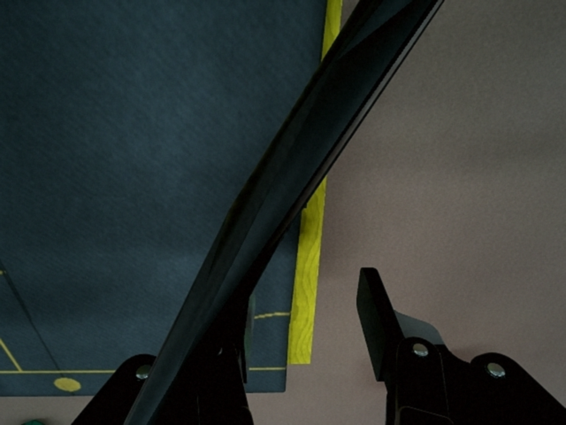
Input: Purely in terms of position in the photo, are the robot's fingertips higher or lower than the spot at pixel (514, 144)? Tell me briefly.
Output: The robot's fingertips are lower in the photo.
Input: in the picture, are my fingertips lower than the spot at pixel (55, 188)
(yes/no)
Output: Yes.
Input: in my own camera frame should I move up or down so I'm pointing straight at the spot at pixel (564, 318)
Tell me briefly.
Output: It has to go down to point at the spot at pixel (564, 318).
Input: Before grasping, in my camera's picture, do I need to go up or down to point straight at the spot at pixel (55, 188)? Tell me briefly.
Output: Head up to aim at the spot at pixel (55, 188).
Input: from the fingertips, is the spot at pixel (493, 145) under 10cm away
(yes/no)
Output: no
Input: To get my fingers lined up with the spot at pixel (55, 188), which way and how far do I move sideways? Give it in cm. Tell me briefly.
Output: Around 10.5cm to the left.
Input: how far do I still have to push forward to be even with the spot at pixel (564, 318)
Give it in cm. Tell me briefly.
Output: Approximately 13.8cm.
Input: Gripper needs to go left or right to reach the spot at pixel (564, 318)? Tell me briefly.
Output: Right.
